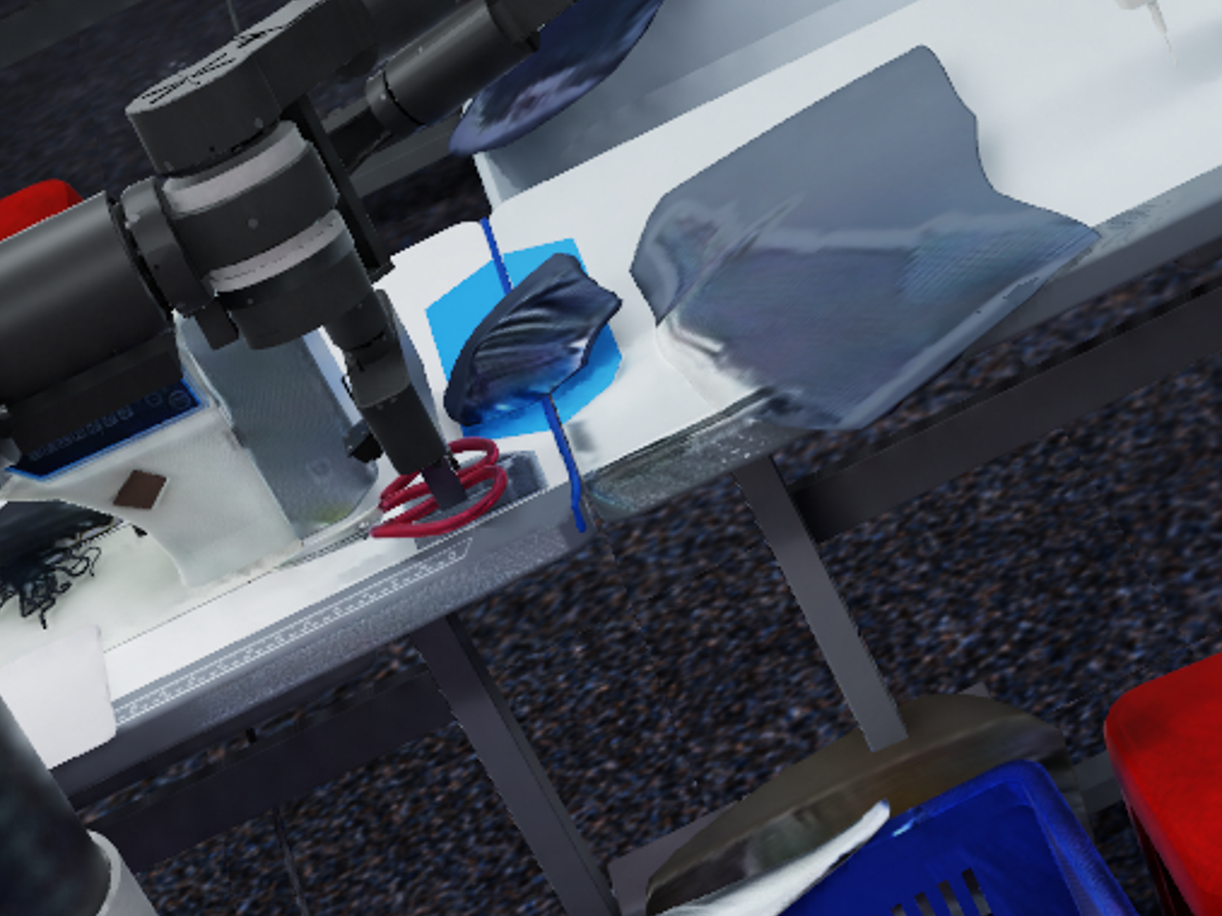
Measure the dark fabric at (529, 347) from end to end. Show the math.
Physical span: about 16.1 cm
Endpoints: (455, 421), (595, 282)
Span in pixels = sqrt((595 - 455)^2 + (421 - 282)^2) = 197 px
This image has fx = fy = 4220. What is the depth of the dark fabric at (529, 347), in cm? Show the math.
Distance from the camera = focal length * physical span / span in pixels = 4220 * 16.1 / 197 = 344.9 cm
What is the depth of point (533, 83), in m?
3.888
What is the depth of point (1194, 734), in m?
3.248
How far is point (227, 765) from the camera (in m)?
3.690
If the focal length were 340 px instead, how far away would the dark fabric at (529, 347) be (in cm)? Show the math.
Distance from the camera = focal length * physical span / span in pixels = 340 * 16.1 / 197 = 27.8 cm
